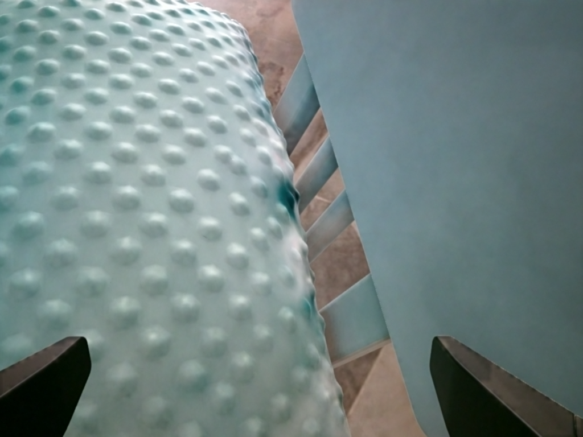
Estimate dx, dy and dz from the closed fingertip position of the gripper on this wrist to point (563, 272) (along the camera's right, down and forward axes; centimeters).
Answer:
(10.5, -1.5, 4.2)

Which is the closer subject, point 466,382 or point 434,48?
point 466,382

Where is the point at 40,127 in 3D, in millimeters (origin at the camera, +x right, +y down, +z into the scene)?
(-140, -50, 231)

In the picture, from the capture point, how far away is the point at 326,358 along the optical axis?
0.871 feet

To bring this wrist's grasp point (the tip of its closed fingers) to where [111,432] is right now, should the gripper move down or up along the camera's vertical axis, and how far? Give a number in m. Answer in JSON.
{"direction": "down", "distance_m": 0.061}

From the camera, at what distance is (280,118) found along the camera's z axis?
1.282 ft

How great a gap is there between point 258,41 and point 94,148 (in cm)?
90.5

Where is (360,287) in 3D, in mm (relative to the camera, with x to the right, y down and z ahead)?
(45, 45, 269)

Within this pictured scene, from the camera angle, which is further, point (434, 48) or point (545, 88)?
point (434, 48)

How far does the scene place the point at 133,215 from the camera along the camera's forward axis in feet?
0.72

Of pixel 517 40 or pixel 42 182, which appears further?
pixel 42 182

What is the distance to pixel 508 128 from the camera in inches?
6.63

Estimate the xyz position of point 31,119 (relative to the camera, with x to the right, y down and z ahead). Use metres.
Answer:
(-0.149, -0.057, 0.238)

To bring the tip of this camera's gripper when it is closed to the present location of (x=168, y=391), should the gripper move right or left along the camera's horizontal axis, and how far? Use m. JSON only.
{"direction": "left", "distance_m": 0.050}

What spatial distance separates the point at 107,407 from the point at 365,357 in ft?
1.90

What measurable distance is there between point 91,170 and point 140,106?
0.198ft

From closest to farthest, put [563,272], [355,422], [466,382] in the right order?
[466,382] < [563,272] < [355,422]

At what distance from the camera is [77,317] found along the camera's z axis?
194mm

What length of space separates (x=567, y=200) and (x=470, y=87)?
6.8cm

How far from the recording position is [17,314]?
0.622ft

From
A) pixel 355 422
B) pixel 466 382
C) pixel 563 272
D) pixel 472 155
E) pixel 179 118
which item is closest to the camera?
pixel 466 382

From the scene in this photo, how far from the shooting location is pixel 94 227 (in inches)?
8.26

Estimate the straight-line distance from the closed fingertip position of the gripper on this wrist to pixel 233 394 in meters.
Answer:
0.12

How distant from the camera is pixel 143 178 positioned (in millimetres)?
233

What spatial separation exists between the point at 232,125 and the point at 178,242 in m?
0.10

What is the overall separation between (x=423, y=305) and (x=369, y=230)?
60 mm

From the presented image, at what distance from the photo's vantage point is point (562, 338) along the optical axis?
147 mm
